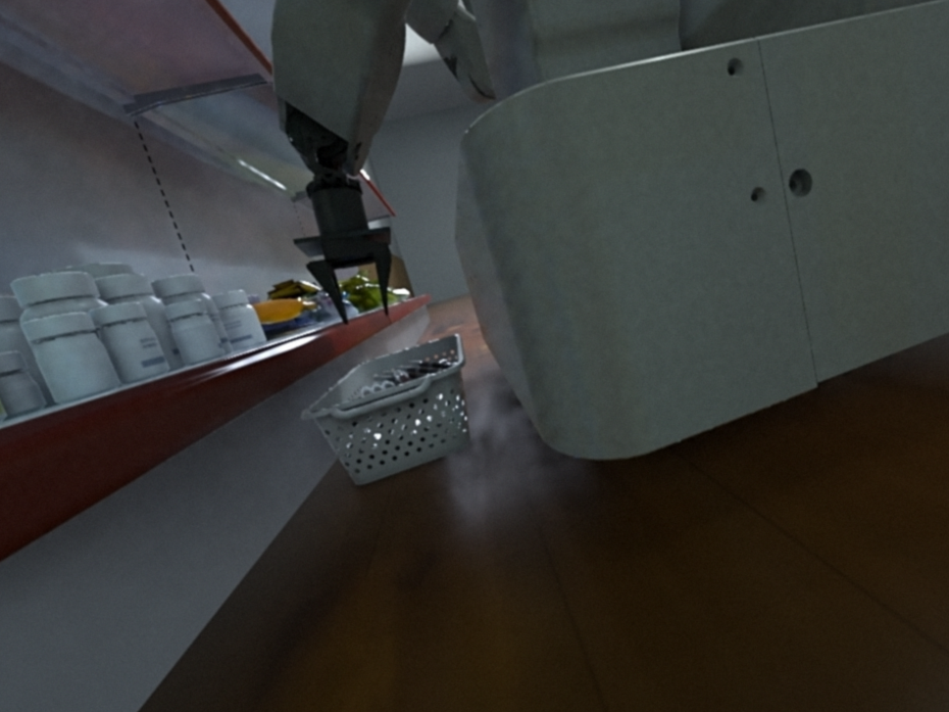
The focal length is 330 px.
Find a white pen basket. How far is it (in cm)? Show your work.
Position in the image: (341, 414)
Opposite edges: (325, 436), (464, 387)
Span in the image = sqrt((464 - 325)^2 + (436 - 387)^2) = 147 px
True span ≈ 14.9 cm
Distance = focal length * true span / span in the image = 330 * 14.9 / 147 = 33.4 cm
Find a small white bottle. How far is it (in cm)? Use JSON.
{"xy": [71, 358], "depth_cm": 22.4}
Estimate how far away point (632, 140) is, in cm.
15.7
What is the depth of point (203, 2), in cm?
51.5
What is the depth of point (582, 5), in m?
0.304
